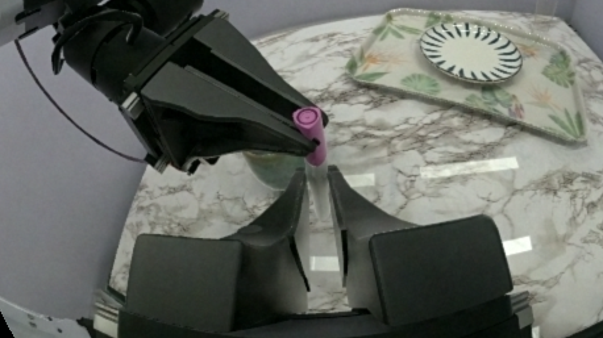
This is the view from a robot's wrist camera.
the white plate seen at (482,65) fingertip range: 40cm.
